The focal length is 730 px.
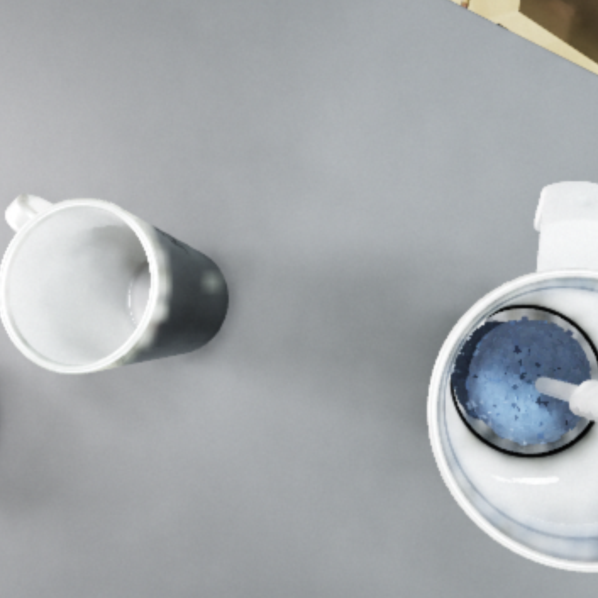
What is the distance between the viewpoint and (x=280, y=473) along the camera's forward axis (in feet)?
1.495

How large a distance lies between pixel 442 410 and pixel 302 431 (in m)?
0.234

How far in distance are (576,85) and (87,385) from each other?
36.3cm

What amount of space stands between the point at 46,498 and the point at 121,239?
0.608 ft

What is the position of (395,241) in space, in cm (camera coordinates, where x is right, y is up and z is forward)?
(6.0, 3.6, 44.8)

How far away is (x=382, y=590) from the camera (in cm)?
43.7

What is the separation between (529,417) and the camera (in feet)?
1.111

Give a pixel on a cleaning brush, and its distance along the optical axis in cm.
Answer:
(536, 383), 33.5 cm

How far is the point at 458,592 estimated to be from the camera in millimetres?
426

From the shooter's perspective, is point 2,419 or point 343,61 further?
point 2,419

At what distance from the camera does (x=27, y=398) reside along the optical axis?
50.0 cm

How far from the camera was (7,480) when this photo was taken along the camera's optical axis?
1.640 feet

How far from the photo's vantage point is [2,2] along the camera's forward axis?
527mm

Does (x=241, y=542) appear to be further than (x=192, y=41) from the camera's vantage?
No

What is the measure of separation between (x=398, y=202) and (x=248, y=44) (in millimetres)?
149

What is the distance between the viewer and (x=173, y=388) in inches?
18.74

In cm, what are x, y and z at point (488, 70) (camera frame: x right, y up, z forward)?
(11.8, 14.2, 44.0)

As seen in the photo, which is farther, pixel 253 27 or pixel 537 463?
pixel 253 27
